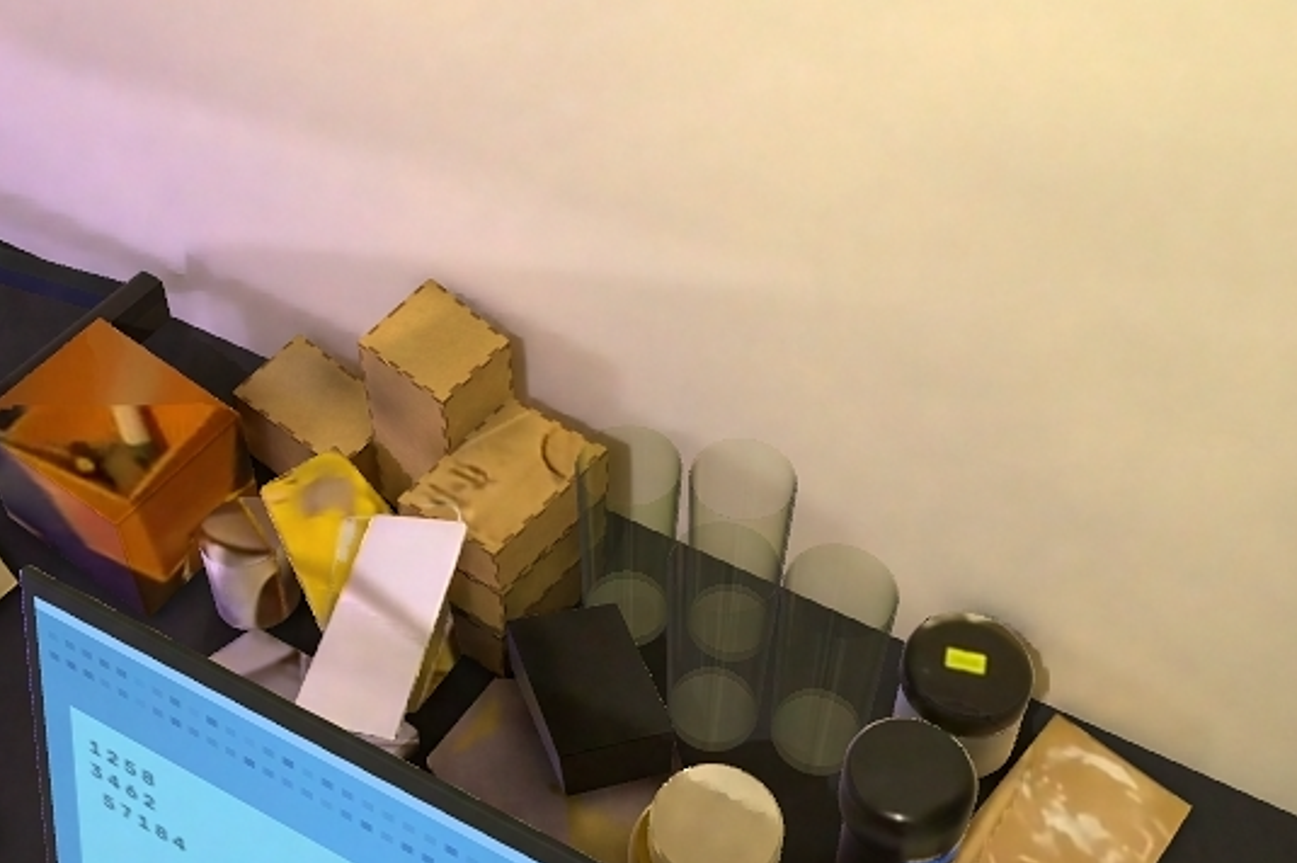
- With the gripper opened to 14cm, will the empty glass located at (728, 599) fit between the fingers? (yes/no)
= yes
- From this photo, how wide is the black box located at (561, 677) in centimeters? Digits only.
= 7.2
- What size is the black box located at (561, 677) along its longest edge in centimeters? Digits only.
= 10.4
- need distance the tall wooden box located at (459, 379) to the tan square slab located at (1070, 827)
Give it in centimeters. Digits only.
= 42.6
